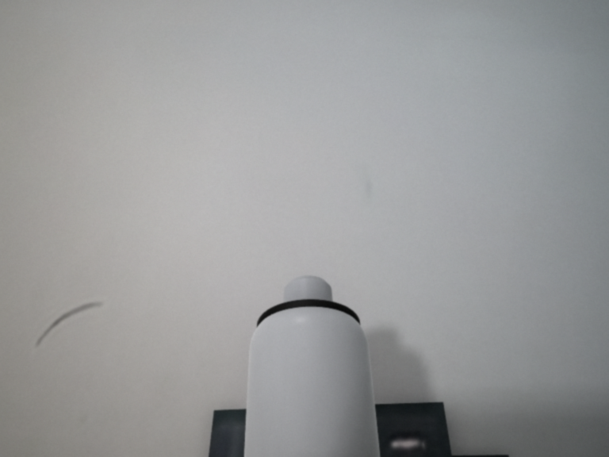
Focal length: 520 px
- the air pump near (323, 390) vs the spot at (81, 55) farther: the spot at (81, 55)
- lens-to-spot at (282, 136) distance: 35 cm
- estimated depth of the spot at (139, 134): 35 cm
